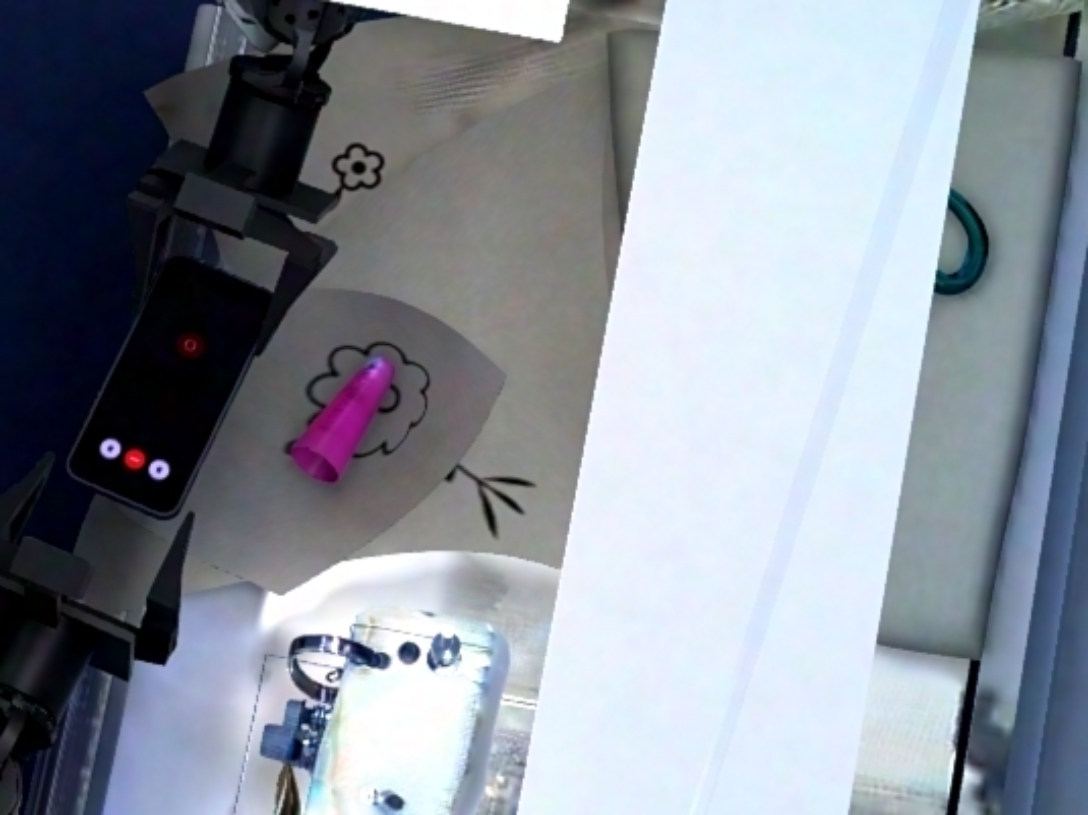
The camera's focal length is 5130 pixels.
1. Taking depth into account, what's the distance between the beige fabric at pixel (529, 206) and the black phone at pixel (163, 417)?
1.2 feet.
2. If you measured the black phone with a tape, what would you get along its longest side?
0.5 feet.
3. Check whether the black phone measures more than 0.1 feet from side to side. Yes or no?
Yes.
